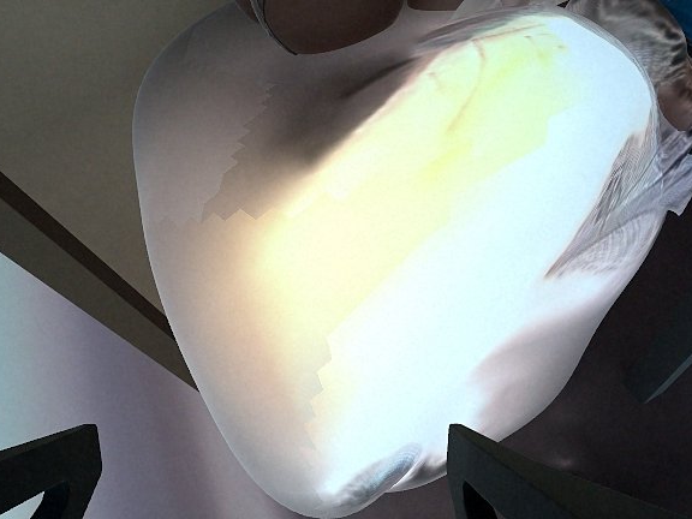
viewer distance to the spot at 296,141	272 mm
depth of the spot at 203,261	282 mm
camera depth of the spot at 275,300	266 mm
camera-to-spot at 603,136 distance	279 mm
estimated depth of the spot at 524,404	602 mm
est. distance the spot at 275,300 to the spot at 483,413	401 mm
